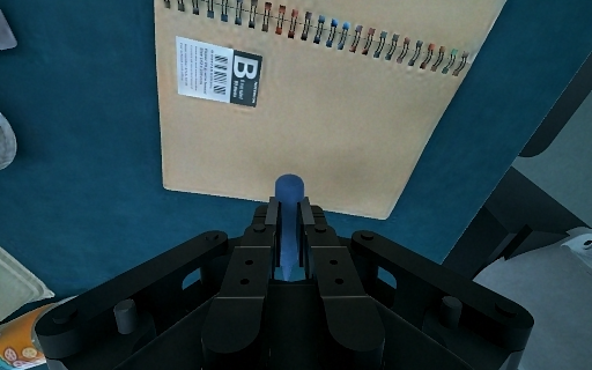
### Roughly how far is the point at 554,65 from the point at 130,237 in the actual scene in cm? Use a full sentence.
The 3D distance between the point at 554,65 and the point at 130,237 comes to 39.4 cm.

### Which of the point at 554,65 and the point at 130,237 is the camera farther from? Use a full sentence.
Of the pair the point at 554,65 and the point at 130,237, the one farther out is the point at 130,237.

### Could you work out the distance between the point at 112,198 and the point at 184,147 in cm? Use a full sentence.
Between the point at 112,198 and the point at 184,147, the distance is 9.5 cm.

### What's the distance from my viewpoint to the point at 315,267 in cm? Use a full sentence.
Judging by eye, the point at 315,267 is 8.4 cm from the camera.

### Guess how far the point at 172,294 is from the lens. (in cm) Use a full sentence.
The camera sees the point at 172,294 at a depth of 9.1 cm.

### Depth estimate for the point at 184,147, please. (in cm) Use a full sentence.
Along the camera's viewing axis, the point at 184,147 is 22.8 cm out.

